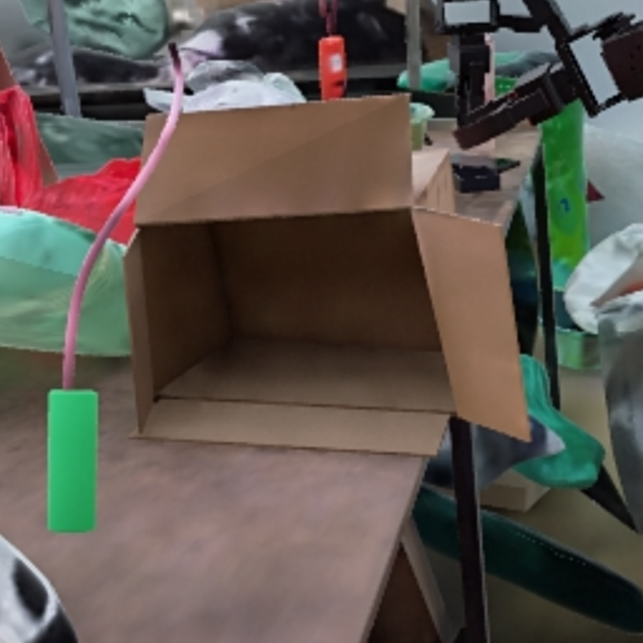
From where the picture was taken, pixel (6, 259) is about 5 ft away.
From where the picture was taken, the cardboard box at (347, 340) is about 6 ft away.
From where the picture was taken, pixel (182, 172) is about 5 ft away.
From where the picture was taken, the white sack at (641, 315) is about 9 ft away.
